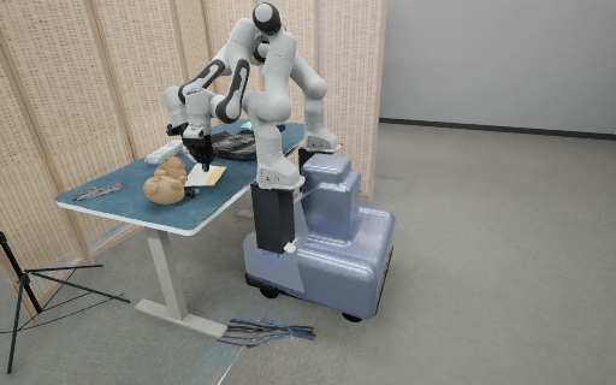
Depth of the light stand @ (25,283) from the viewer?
5 feet
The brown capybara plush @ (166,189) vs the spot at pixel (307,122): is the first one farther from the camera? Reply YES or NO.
NO
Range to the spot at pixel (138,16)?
7 feet
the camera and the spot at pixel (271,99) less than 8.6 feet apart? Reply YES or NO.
YES
